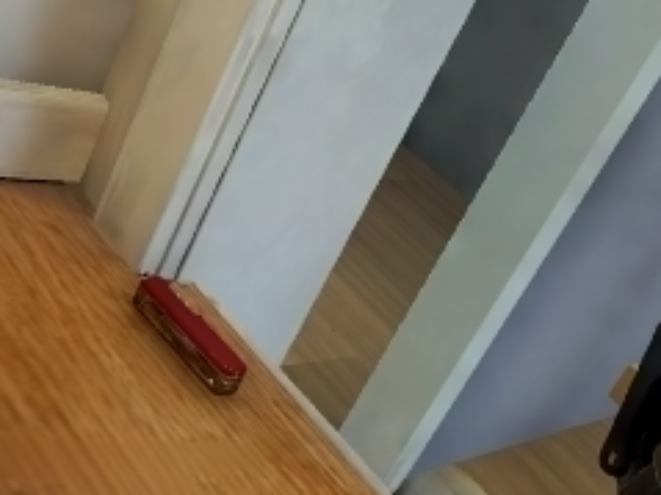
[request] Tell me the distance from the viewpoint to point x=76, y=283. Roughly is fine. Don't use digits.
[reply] Fifty-four centimetres
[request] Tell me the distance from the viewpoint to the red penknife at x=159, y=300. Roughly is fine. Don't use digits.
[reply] Fifty-three centimetres
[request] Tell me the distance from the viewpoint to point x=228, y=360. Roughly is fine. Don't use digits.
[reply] Fifty centimetres
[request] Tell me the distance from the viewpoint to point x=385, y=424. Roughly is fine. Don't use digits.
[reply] One hundred seventy-two centimetres
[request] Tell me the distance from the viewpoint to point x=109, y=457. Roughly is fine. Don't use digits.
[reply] Forty-three centimetres
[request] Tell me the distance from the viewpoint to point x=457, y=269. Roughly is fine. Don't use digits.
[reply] One hundred sixty centimetres
